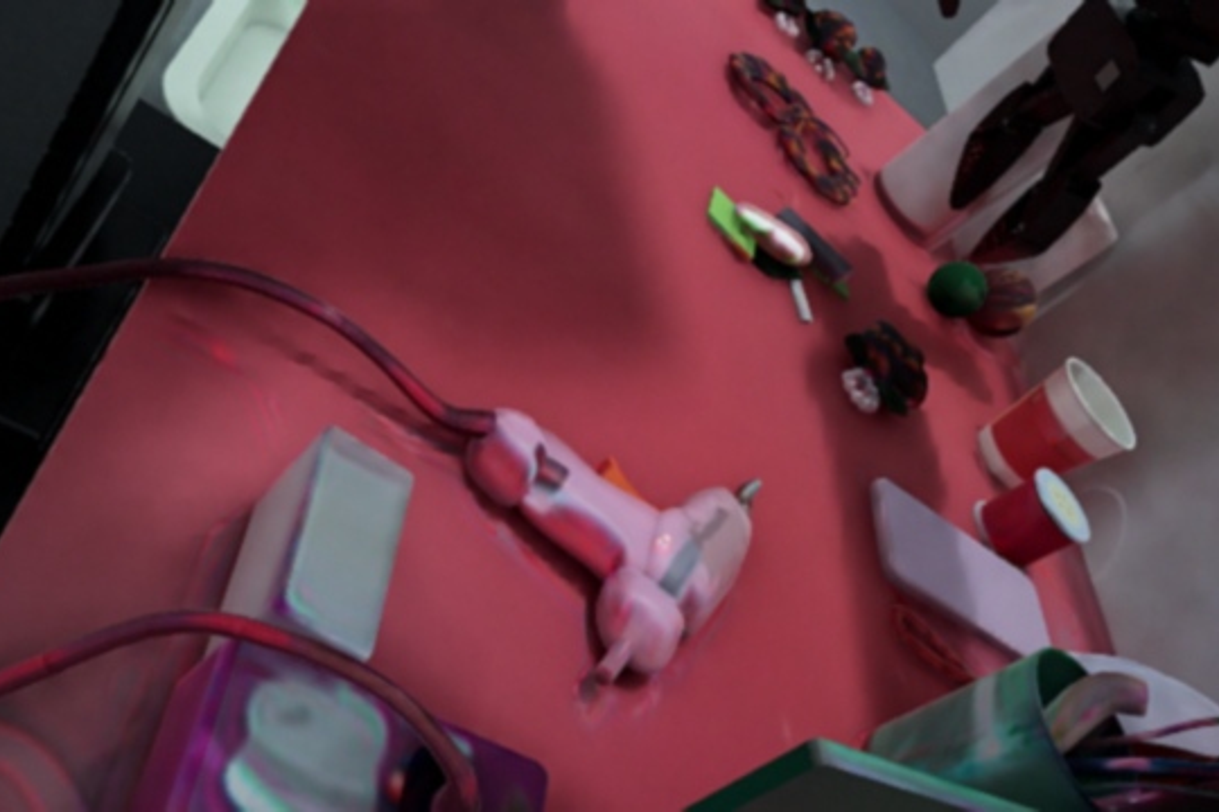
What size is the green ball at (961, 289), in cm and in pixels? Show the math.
True size ≈ 4.5 cm
Edge pixels: (925, 289), (986, 289)
Apparent size = 986 - 925 = 61 px
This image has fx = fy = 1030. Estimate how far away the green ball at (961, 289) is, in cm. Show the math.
Depth = focal length × true size / apparent size = 1030 × 4.5 / 61 = 76.0 cm
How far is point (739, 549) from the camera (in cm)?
42.5
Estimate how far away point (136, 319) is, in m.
0.317
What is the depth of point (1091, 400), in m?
0.718
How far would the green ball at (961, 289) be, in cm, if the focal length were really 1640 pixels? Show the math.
Depth = focal length × true size / apparent size = 1640 × 4.5 / 61 = 121.0 cm
